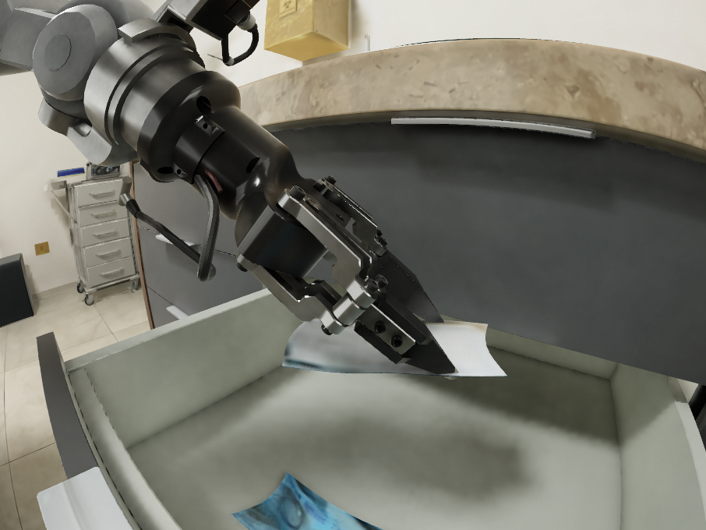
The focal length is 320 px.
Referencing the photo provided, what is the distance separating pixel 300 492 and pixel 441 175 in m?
0.274

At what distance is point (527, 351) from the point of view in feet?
1.360

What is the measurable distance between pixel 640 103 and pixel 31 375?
81.70 inches

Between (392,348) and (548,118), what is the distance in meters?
0.173

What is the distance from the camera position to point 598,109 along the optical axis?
13.9 centimetres

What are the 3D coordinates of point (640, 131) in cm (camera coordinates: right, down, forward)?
(17.7, -8.3, 12.7)

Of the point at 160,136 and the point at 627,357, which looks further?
the point at 627,357

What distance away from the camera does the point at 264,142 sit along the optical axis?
0.140 m

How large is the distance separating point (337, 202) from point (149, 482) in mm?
276

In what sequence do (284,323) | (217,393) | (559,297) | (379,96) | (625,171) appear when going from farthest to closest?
(284,323) > (217,393) > (379,96) > (559,297) > (625,171)

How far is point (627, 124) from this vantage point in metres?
0.130

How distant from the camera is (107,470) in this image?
106mm

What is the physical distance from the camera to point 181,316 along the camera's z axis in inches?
21.71

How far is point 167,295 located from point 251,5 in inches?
24.37

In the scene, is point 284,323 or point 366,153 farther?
point 284,323

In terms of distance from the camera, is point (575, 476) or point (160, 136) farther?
point (575, 476)

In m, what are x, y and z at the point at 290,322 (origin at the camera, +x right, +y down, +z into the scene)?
(-0.078, 0.072, 0.389)

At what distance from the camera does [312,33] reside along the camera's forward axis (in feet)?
2.174

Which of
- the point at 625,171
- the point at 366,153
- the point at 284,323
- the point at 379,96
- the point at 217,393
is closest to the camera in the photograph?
the point at 625,171

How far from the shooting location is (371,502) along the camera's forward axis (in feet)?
0.671

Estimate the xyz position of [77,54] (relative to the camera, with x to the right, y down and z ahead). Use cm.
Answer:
(-15.1, -12.0, 10.1)

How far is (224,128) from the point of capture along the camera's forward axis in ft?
0.437

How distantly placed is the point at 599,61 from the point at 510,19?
639 mm
